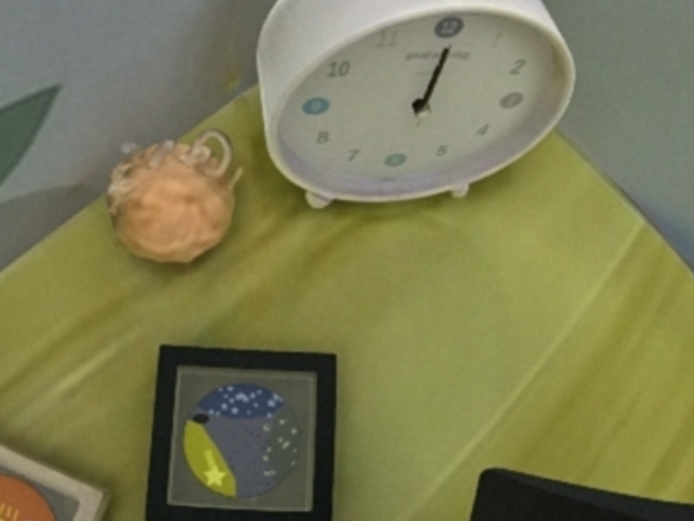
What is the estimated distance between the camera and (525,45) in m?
0.211

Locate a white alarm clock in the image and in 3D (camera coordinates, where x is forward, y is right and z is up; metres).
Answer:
(455,20), at (0.193, 0.038, 0.077)

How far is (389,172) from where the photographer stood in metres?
0.277

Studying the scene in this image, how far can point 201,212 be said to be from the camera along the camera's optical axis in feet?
0.747

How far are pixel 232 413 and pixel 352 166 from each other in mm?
115

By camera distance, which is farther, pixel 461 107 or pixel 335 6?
pixel 461 107

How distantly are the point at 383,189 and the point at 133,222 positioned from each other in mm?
113

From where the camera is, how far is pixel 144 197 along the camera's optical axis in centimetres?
22.2

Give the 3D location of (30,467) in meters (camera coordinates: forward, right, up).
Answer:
(0.197, -0.112, -0.078)

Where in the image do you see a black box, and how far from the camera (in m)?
(292, 399), 0.234 m

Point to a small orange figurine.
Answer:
[166,181]

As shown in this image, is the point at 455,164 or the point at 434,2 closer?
the point at 434,2

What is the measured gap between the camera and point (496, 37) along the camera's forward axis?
20.4cm

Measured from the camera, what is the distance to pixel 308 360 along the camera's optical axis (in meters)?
0.232

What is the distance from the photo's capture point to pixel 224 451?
0.723 ft

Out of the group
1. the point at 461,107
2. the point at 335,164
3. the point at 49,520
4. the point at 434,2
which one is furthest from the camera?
the point at 335,164

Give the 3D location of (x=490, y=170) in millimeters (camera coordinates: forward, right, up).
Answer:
(271, 65, 39)

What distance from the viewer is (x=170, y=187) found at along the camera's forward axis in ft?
0.732

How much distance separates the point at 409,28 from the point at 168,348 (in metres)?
0.143
